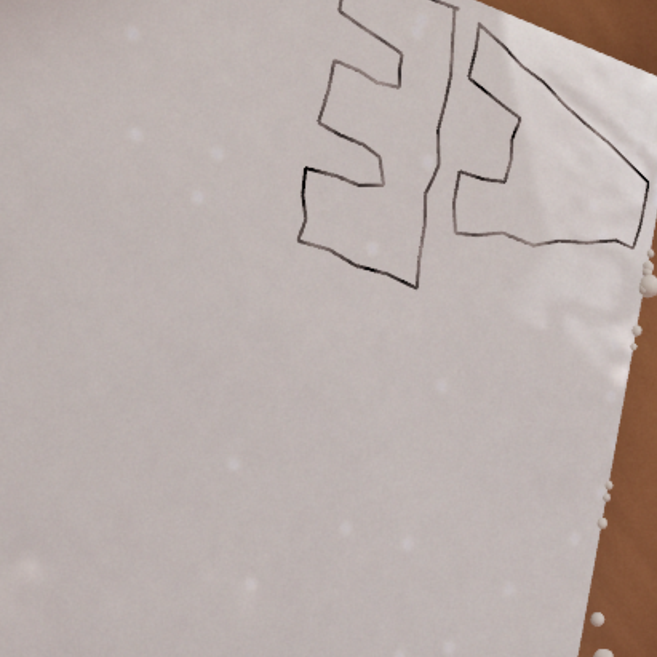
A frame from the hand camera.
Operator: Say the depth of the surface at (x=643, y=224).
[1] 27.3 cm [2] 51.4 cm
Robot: 1
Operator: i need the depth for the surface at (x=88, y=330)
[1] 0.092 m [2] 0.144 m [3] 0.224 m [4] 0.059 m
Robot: 3
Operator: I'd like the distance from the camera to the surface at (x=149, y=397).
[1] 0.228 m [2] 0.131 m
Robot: 1
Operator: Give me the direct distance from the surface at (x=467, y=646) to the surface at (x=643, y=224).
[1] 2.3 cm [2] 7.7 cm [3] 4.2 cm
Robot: 2
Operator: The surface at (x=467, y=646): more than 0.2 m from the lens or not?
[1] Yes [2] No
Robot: 1
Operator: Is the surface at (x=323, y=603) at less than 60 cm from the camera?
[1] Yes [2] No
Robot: 1
